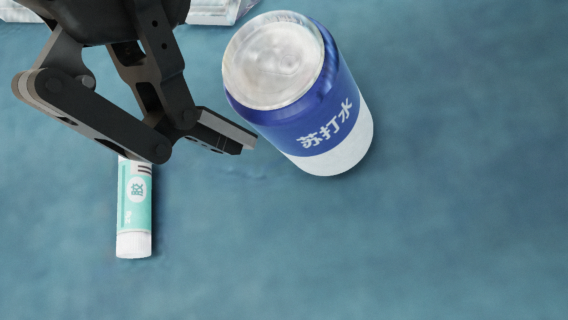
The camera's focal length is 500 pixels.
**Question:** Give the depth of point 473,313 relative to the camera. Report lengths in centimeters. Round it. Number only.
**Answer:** 29

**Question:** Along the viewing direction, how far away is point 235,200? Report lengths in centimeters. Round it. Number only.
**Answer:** 37

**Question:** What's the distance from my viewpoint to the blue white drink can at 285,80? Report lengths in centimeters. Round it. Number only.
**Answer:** 25

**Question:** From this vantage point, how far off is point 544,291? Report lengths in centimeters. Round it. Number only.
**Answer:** 28

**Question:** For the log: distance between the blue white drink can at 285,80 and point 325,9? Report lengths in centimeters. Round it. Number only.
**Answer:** 16

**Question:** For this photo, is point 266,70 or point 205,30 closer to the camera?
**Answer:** point 266,70

